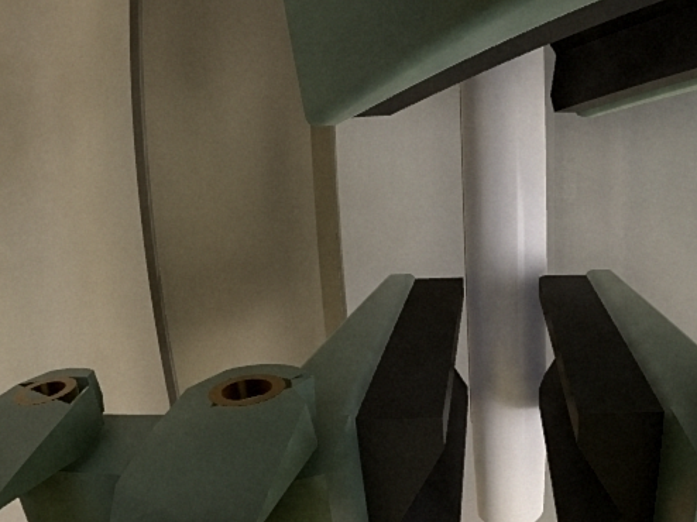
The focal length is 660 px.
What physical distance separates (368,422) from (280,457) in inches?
0.65

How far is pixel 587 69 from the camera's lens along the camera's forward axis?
0.10 m

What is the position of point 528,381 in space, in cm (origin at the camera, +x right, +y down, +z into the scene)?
(2.8, 1.9, 9.9)

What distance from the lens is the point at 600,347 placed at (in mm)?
66

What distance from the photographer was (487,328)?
98 mm

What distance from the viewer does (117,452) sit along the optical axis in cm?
5.1

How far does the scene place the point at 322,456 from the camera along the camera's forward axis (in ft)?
0.15

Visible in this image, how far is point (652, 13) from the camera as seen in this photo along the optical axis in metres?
0.09

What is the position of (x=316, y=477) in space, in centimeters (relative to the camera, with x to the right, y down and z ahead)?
(-0.3, 1.5, 4.4)

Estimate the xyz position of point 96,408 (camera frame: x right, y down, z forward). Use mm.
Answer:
(-22, 12, 54)

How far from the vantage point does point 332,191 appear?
0.16m

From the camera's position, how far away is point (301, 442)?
0.04 meters

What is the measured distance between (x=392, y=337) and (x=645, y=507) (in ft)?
0.11

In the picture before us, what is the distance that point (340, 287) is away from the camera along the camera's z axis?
0.16 metres
